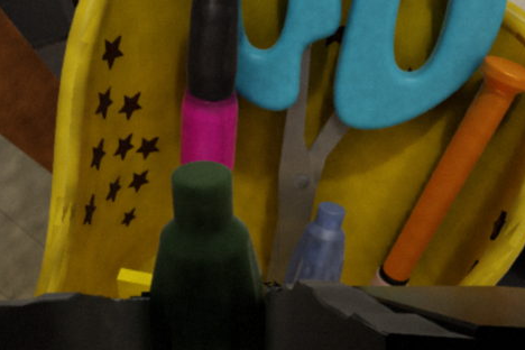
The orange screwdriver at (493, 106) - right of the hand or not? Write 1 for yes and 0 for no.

1

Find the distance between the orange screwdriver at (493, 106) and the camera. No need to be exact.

13 cm

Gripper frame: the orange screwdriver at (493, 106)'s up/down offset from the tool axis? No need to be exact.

Up: 3 cm

